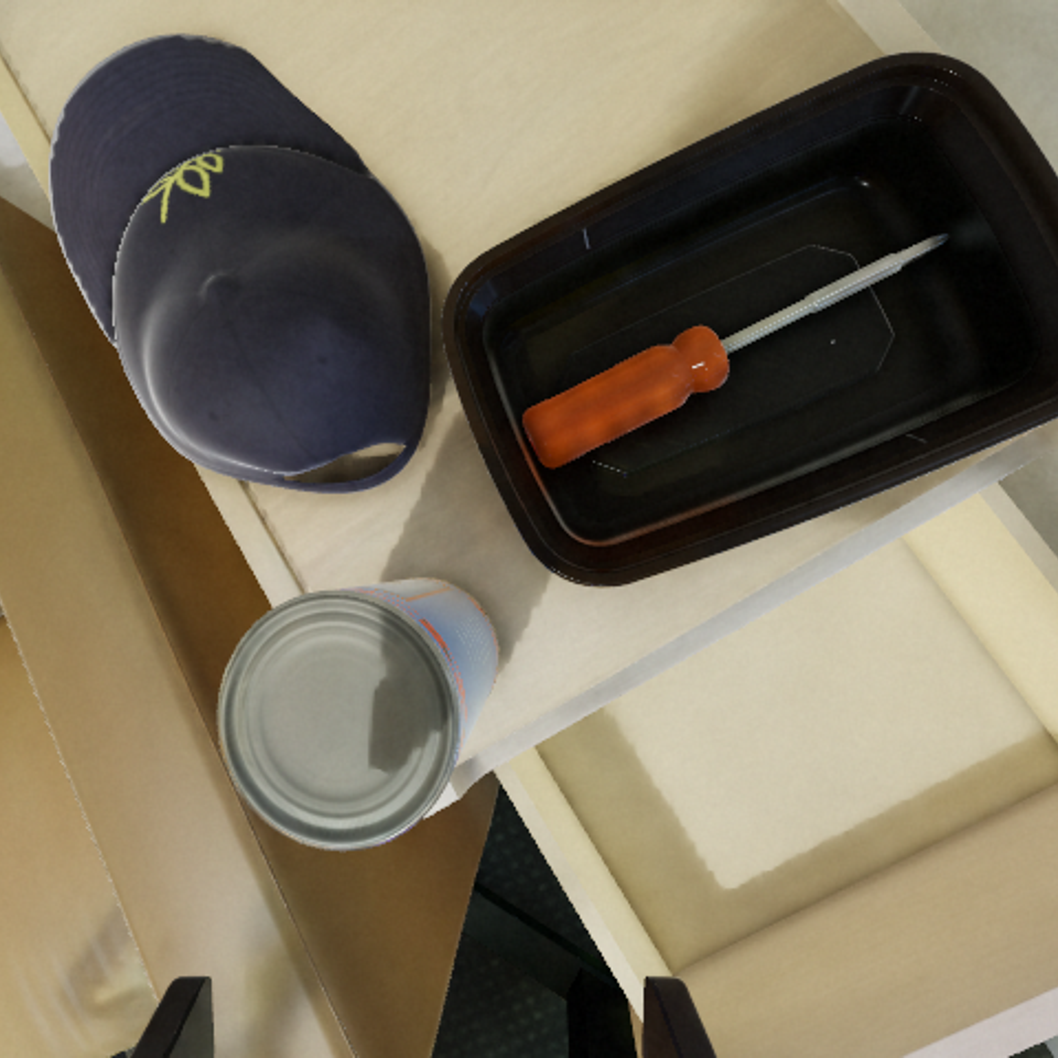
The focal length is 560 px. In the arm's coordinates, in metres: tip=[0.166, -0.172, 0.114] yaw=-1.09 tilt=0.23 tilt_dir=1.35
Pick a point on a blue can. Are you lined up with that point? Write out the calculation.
Blue can: pixel (355, 695)
Spot straight below the gripper: (501, 726)
Offset right in the image ≈ -0.029 m
Offset up in the image ≈ 0.050 m
Image right, in the arm's axes = (cos(yaw), sin(yaw)) = (cos(-1.09), sin(-1.09)) = (0.462, -0.887)
Image up, in the arm's axes = (-sin(yaw), cos(yaw)) = (0.887, 0.462)
Move = offset right * image right + offset up * image up = -0.029 * (0.462, -0.887) + 0.050 * (0.887, 0.462) = (0.031, 0.049) m
Goal = tip + move = (0.166, -0.172) + (0.031, 0.049) = (0.197, -0.123) m
Distance to move = sqrt(0.031^2 + 0.049^2) = 0.058 m
Lined up (within 0.02 m)? 0.058 >= 0.02, so no
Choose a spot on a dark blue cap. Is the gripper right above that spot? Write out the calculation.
Dark blue cap: pixel (298, 300)
Spot straight below the gripper: (501, 726)
Offset right in the image ≈ -0.067 m
Offset up in the image ≈ 0.191 m
Image right, in the arm's axes = (cos(yaw), sin(yaw)) = (cos(-1.09), sin(-1.09)) = (0.462, -0.887)
Image up, in the arm's axes = (-sin(yaw), cos(yaw)) = (0.887, 0.462)
Move = offset right * image right + offset up * image up = -0.067 * (0.462, -0.887) + 0.191 * (0.887, 0.462) = (0.138, 0.148) m
Goal = tip + move = (0.166, -0.172) + (0.138, 0.148) = (0.304, -0.024) m
Distance to move = sqrt(0.138^2 + 0.148^2) = 0.202 m
Lined up (within 0.02 m)? 0.202 >= 0.02, so no
